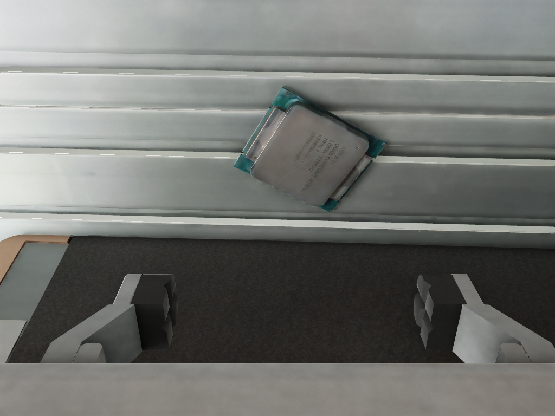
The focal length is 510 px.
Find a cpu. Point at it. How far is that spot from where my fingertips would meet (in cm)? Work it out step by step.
Where the fingertips would meet: pixel (295, 288), depth ~ 16.8 cm
Cpu: pixel (298, 149), depth ~ 22.2 cm
Ahead = object depth - fingertip depth = 22.2 - 16.8 = 5.4 cm
Right of the fingertips ~ 0.3 cm
Down from the fingertips ~ -5.2 cm
Straight-line distance = sqrt(ahead**2 + right**2 + down**2) = sqrt(5.4**2 + 0.3**2 + (-5.2)**2) = 7.5 cm
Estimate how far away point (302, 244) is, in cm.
26.0
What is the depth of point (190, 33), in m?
0.197
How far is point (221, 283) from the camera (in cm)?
23.9
